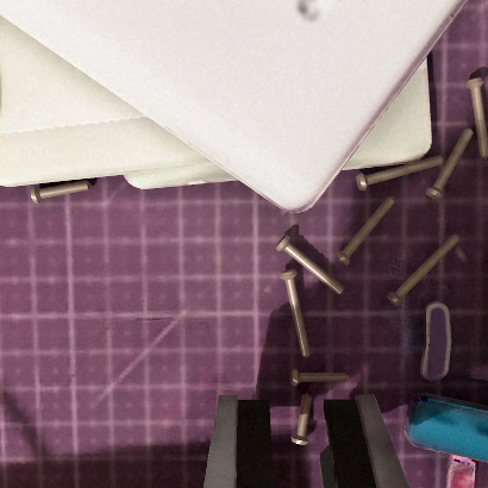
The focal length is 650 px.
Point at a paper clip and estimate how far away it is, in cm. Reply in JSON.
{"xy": [437, 349], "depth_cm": 17.0}
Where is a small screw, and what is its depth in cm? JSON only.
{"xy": [302, 427], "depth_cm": 17.1}
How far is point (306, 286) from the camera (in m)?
0.17
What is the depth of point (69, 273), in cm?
17.2
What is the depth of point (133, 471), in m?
0.18
